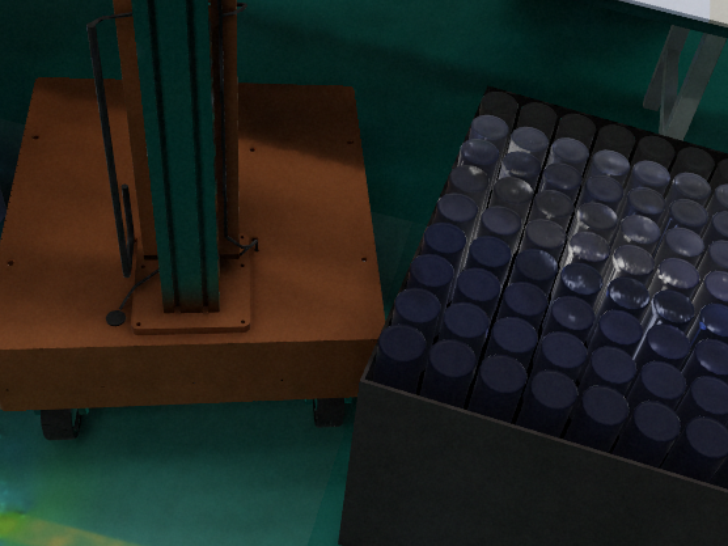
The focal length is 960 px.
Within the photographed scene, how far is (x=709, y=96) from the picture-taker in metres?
2.49

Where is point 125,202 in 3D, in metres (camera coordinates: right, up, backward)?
(-0.347, 0.104, -1.433)

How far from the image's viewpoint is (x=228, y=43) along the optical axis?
46.74 inches

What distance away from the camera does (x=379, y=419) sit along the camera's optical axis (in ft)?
4.20

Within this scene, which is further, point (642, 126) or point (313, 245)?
point (642, 126)

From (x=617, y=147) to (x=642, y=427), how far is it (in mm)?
547

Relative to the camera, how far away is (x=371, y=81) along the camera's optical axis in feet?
7.84

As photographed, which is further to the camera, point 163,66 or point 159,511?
point 159,511

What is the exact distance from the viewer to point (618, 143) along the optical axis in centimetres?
155.4

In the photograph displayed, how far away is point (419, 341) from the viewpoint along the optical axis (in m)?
1.25

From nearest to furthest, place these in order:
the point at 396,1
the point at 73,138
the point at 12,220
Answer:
1. the point at 12,220
2. the point at 73,138
3. the point at 396,1

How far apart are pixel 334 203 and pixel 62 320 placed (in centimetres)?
47.8

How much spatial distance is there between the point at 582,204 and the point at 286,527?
2.333 feet

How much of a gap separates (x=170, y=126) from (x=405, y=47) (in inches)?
56.21

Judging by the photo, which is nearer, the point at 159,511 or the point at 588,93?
the point at 159,511

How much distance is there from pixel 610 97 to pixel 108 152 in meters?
1.57

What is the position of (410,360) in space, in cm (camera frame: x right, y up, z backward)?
(6.0, -11.2, -122.5)

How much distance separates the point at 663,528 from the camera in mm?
1258

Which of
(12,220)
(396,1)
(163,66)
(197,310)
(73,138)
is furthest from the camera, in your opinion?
(396,1)

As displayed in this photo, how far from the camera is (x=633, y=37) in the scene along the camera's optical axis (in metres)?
2.64

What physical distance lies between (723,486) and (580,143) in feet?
1.98

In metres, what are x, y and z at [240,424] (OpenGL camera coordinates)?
(-0.215, -0.266, -1.709)

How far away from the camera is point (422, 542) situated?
4.874 ft
